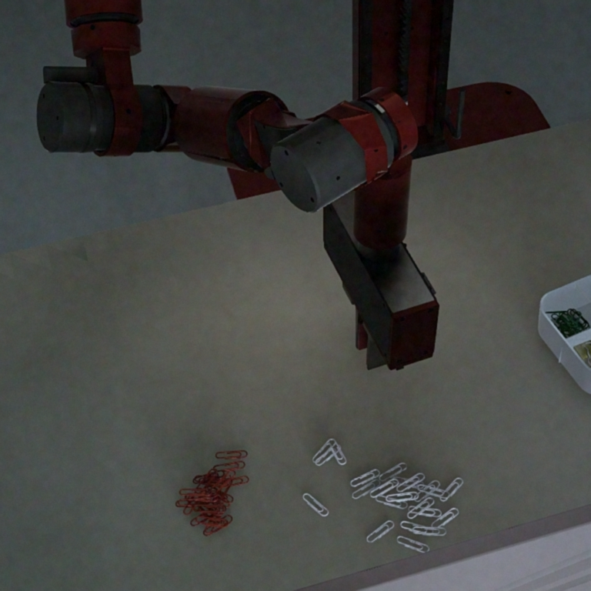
[INFO] distance from camera to the spot at (459,143): 193.3 cm
[INFO] lens-to-spot at (569,567) distance: 72.5 cm
[INFO] distance from the spot at (584,578) to the spot at (459,143): 126.7 cm
[INFO] the spot at (366,252) z distance from camera: 101.6 cm
[INFO] the spot at (512,128) vs the spot at (584,578) depth delta: 120.8 cm
[INFO] the spot at (575,352) distance from lens: 110.4 cm
[INFO] camera depth of the spot at (487,121): 196.5 cm
